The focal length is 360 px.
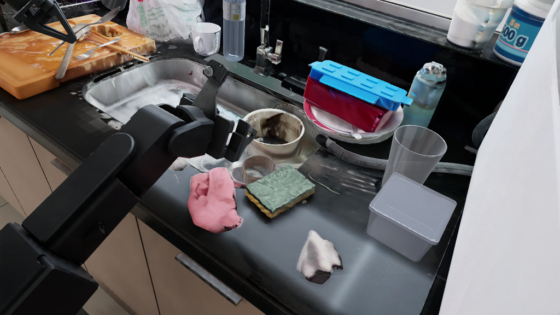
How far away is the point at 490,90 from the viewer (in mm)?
744

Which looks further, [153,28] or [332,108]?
[153,28]

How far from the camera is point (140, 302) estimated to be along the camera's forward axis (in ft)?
3.440

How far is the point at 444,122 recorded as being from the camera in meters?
0.834

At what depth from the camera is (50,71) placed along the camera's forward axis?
2.756 ft

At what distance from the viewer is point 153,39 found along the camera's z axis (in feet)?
3.517

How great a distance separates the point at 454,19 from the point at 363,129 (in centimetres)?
29.4

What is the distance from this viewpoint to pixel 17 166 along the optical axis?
1105 mm

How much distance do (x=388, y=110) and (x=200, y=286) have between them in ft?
1.682

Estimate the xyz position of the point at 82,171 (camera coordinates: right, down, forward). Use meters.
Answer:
(-0.232, 0.017, 0.419)

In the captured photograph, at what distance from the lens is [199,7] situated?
41.02 inches

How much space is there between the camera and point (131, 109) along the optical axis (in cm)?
98.3

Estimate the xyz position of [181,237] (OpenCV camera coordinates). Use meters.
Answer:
(-0.160, 0.130, 0.581)

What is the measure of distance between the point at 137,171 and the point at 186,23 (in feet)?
2.302

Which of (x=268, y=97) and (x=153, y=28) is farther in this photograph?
(x=153, y=28)

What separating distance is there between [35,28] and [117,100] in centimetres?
30.7

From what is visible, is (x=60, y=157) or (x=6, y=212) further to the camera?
(x=6, y=212)
